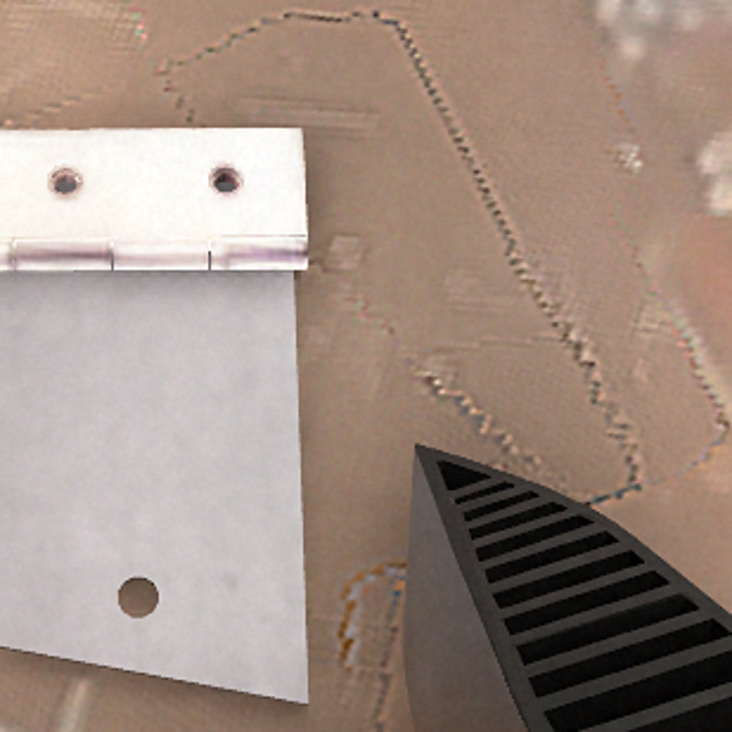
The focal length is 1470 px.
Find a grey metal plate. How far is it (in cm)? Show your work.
Position in the image: (46, 517)
Endpoints: (39, 270), (39, 655)
Size in pixels = 655 - 270 = 385 px
True size ~ 4.5 cm
Depth = focal length * true size / size in pixels = 1470 * 4.5 / 385 = 17.2 cm
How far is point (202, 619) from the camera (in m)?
0.159
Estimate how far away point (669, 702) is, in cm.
10.5
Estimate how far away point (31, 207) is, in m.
0.175
